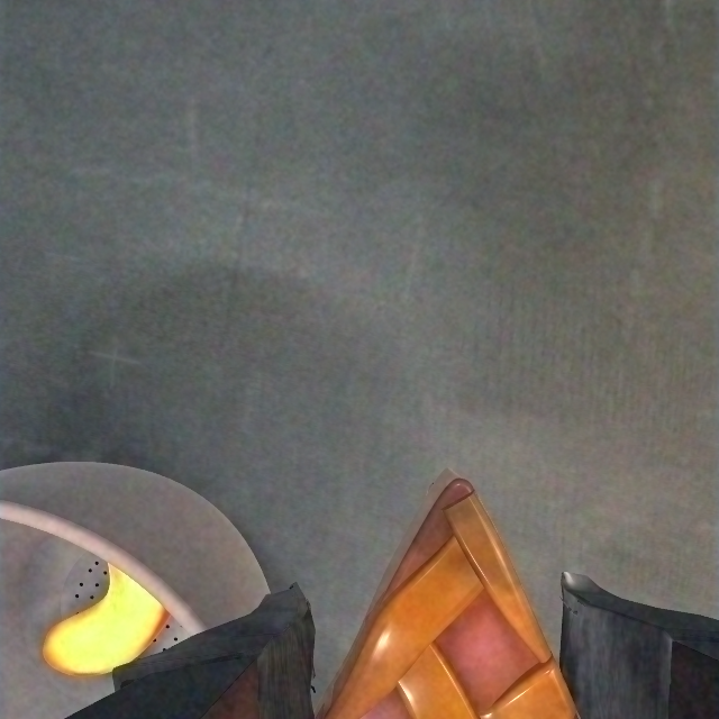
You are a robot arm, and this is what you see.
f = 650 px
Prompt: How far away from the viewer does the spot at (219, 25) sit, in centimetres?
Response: Depth: 22.4 cm.

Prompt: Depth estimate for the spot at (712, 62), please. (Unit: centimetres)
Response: That's 22.5 cm.

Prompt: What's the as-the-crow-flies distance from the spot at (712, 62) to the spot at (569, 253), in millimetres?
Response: 82 mm or so.

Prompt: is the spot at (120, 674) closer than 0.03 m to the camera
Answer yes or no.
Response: No.

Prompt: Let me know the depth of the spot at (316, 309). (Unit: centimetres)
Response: About 22.6 cm.

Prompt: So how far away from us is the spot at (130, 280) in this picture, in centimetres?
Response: Estimated at 22.6 cm.

